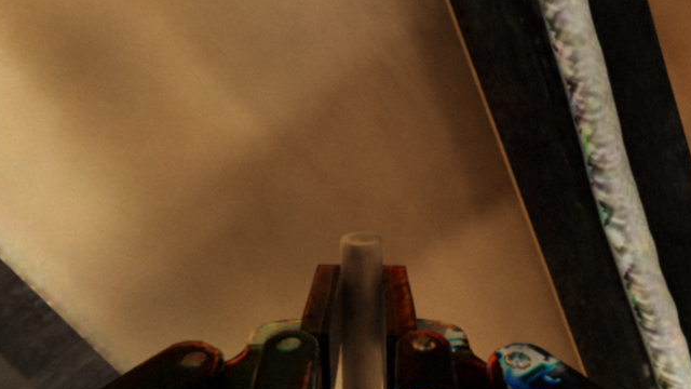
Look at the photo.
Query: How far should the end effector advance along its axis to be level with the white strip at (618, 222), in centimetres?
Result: 4.7
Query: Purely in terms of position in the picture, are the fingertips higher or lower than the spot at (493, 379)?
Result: higher
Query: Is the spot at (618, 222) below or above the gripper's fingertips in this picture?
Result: above
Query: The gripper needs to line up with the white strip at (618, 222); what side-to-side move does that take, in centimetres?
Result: 9.5 right
